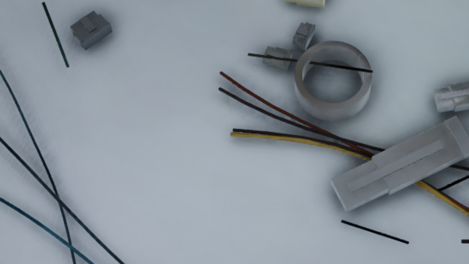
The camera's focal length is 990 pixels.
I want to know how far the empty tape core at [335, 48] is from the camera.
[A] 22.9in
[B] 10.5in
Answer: A
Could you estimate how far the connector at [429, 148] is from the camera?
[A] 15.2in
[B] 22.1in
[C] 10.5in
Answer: B
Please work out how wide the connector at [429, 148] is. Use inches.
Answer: 0.9in
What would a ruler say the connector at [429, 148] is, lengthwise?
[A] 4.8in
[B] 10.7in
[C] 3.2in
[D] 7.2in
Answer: C
